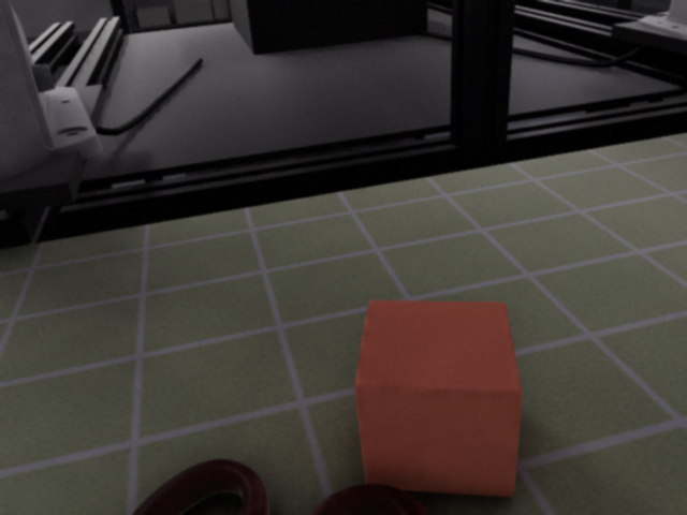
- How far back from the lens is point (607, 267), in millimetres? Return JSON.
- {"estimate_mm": 227}
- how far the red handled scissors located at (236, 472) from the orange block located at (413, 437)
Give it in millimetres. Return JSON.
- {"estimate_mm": 43}
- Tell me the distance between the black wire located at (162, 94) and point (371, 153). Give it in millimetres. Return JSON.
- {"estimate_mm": 254}
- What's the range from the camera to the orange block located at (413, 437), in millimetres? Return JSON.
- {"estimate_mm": 135}
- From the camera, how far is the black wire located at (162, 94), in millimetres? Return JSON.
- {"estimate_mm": 584}
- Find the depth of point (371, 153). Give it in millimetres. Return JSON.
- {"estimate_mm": 443}
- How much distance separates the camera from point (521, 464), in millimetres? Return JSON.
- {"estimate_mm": 151}
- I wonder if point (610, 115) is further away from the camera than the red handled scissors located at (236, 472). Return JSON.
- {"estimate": true}
